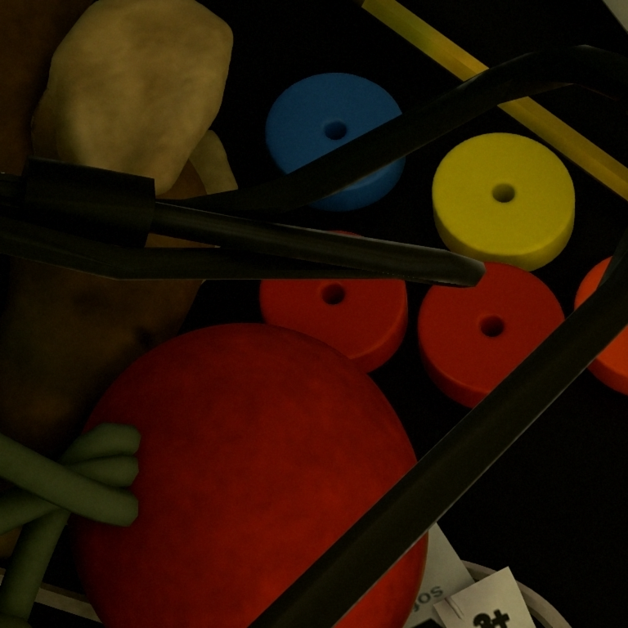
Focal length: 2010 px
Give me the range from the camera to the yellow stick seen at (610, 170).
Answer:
504 mm
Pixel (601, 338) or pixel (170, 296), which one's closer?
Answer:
pixel (601, 338)
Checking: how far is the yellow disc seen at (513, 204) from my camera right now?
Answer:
497 mm
